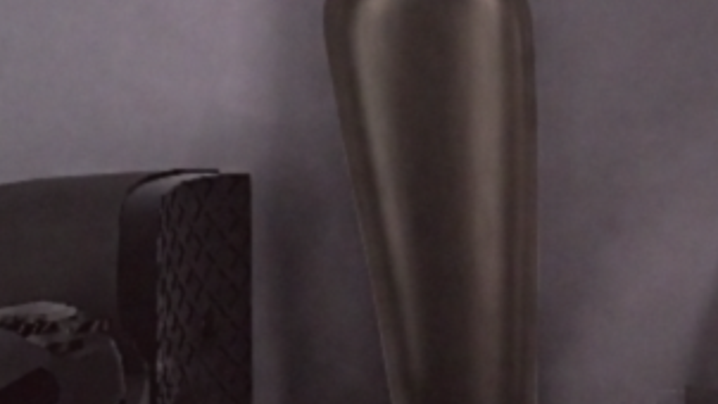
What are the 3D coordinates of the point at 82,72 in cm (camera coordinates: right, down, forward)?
(-2.6, -1.2, 12.2)

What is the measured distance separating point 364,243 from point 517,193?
0.60 inches

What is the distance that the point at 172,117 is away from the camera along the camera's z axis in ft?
0.40

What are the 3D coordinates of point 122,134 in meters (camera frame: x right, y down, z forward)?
(-0.022, -0.006, 0.123)

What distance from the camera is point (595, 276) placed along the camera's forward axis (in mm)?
124

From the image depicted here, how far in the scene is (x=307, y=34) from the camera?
0.12 m

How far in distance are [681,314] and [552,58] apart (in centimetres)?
2.8

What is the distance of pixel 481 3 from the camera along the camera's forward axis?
11.3 cm

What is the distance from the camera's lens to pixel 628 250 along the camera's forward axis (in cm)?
12.3

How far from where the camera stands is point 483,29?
114 millimetres

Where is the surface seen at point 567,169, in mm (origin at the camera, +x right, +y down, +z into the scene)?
(20, -3, 121)

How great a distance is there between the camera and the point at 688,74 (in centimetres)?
11.7

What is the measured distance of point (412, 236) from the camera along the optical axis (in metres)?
0.12

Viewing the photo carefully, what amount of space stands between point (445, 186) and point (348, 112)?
0.037 ft

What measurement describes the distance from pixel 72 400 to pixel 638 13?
67 mm

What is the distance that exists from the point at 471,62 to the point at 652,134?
1.9cm

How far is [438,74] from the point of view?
115mm

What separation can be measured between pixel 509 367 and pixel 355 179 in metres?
0.02
